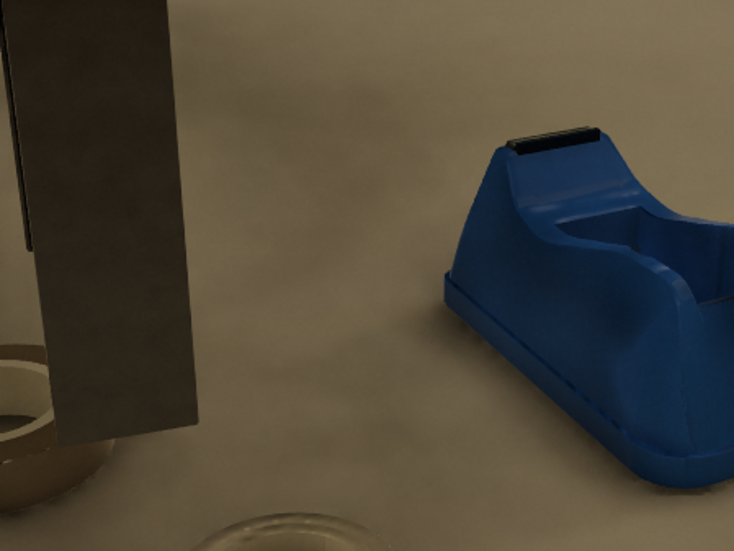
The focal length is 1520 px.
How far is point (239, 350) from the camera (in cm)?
37.6
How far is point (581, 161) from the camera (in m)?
0.386
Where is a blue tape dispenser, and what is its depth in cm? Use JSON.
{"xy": [684, 376], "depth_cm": 31.7}
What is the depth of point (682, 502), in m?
0.320
